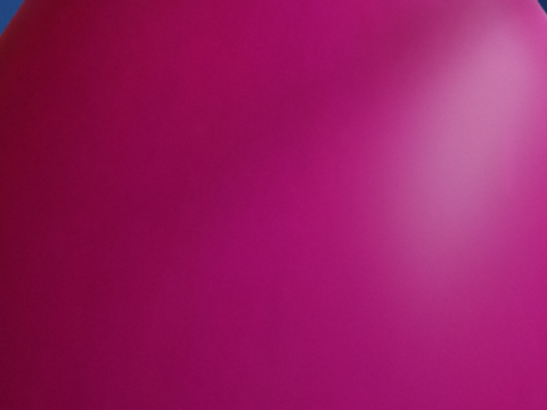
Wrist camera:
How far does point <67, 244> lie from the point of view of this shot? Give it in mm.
About 39 millimeters
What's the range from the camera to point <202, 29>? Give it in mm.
About 41 millimeters
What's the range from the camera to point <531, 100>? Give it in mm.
About 44 millimeters
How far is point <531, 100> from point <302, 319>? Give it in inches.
About 0.8 inches
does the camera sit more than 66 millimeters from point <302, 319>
No
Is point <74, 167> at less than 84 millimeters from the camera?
Yes
